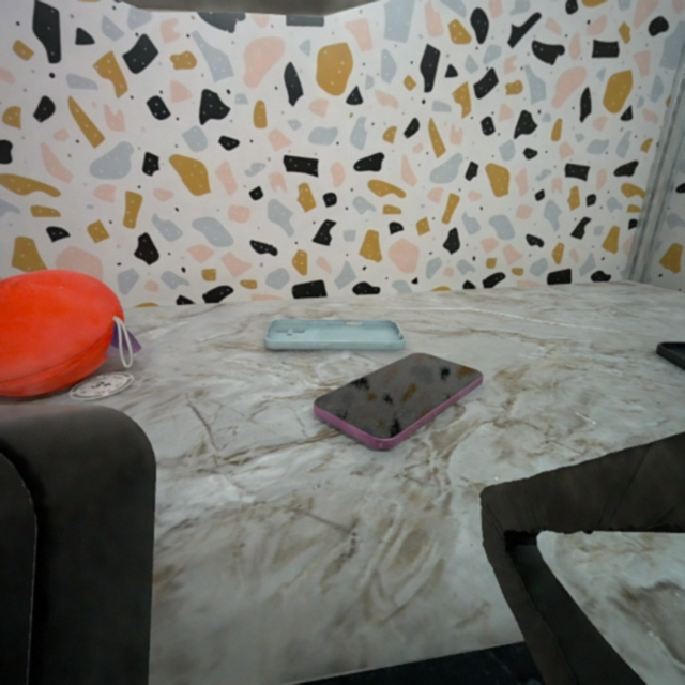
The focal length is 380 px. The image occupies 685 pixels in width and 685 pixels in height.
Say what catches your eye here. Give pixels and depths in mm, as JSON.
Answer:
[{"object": "light blue phone case", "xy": [383, 335], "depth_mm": 437}, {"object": "orange red plush toy", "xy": [47, 334], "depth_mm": 282}, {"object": "dark phone", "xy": [413, 396], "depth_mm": 290}]

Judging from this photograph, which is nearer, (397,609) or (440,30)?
(397,609)

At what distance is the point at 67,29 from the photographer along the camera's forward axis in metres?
0.460

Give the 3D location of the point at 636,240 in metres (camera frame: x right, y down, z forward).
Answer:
(0.585, -0.203, 0.762)

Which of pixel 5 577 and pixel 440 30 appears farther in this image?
pixel 440 30

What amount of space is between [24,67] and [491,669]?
2.298 ft

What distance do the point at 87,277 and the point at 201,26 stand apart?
1.269 ft

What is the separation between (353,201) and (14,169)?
457 millimetres

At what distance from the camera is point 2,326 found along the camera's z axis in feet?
0.892

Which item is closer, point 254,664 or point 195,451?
point 254,664

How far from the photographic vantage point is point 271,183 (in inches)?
22.72

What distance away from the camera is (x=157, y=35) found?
48.4 centimetres

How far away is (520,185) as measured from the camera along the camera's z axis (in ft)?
2.219

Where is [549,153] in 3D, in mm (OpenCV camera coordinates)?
(362, -330, 669)

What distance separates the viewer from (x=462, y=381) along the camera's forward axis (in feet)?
1.038

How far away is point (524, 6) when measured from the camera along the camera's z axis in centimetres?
58.2

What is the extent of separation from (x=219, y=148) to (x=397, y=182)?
0.906ft

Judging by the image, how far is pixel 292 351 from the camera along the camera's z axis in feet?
1.304
